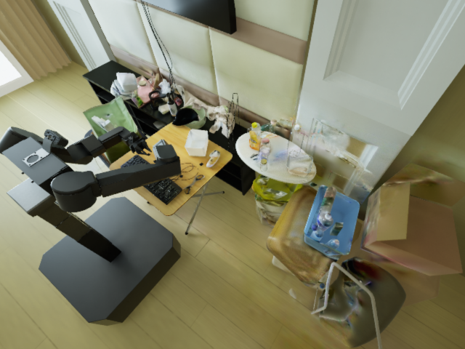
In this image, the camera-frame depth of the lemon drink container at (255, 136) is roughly one hundred forty-seven centimetres.
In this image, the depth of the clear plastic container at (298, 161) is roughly one hundred forty-six centimetres.
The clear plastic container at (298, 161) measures fifteen centimetres across.
